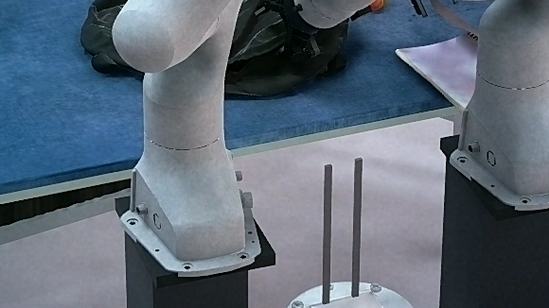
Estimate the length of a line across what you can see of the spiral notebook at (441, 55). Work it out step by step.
Physical size ≈ 10.8 cm
Opposite edges: (424, 78), (467, 23)
Apparent size = sqrt((467 - 424)^2 + (78 - 23)^2) = 70 px
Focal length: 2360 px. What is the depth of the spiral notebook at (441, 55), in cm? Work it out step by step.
Depth = focal length * physical size / apparent size = 2360 * 10.8 / 70 = 364.1 cm
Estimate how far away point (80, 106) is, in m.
3.60
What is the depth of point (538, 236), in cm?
346.6
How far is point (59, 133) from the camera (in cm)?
353.4
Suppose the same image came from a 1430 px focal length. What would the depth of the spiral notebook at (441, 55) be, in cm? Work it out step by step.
Depth = focal length * physical size / apparent size = 1430 * 10.8 / 70 = 220.6 cm
